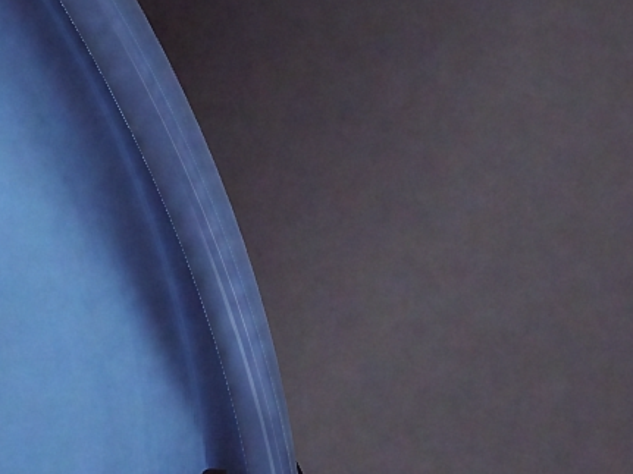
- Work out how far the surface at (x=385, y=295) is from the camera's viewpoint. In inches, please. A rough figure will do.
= 9
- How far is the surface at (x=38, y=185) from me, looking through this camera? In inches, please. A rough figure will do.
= 5
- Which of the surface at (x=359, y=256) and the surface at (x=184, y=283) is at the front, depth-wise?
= surface at (x=184, y=283)
